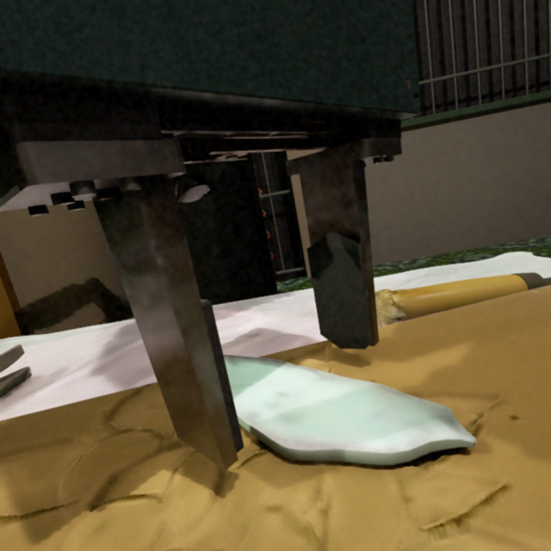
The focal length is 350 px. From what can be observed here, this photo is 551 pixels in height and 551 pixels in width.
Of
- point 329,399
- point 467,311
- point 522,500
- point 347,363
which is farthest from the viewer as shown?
point 467,311

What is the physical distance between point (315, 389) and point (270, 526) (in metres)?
0.048

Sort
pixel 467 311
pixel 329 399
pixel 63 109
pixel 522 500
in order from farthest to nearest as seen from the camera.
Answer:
1. pixel 467 311
2. pixel 329 399
3. pixel 522 500
4. pixel 63 109

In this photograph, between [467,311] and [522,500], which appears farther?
[467,311]

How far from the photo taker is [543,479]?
0.254 ft

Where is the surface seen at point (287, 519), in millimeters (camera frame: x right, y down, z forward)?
(3, 57, 80)

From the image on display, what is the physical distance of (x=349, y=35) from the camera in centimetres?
10.0

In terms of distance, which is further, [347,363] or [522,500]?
[347,363]

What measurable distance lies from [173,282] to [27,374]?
24.5 centimetres

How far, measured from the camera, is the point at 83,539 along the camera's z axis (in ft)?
0.280

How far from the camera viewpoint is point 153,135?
6.3 cm

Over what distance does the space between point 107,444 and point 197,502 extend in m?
0.050

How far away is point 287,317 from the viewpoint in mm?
278

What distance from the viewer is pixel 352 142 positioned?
118 mm

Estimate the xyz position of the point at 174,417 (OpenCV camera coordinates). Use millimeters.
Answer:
(-29, 40, 97)

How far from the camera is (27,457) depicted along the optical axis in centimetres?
12.5

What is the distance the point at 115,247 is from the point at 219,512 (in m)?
0.071

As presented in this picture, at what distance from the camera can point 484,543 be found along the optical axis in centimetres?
6.8

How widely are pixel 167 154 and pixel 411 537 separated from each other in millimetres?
90

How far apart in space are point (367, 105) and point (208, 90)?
61 mm

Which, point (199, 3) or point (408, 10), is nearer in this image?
point (199, 3)

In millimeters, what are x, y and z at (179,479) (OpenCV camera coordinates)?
(-28, 59, 99)

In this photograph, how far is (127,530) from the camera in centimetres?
8.6
